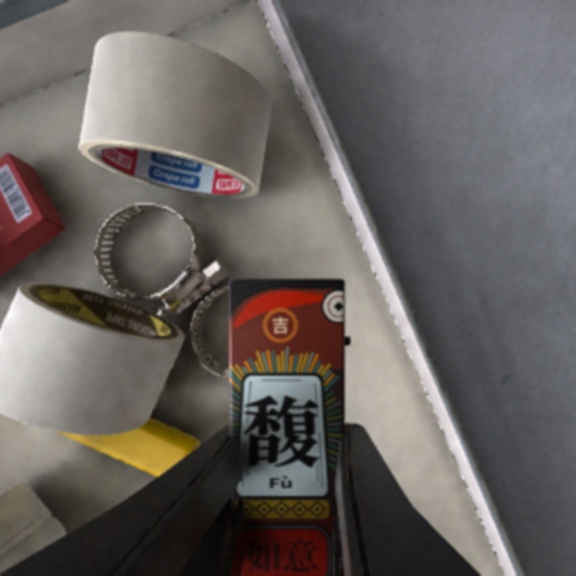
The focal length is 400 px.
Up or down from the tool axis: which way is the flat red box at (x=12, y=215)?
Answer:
up
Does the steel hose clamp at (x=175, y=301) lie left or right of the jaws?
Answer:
left
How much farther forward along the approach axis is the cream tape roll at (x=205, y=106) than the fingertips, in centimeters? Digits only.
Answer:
4.8
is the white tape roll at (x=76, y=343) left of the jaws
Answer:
Yes
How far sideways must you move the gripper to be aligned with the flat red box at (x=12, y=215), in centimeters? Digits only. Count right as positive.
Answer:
-10.5
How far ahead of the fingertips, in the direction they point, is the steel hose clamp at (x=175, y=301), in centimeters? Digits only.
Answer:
6.4
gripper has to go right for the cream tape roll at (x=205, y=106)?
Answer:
No
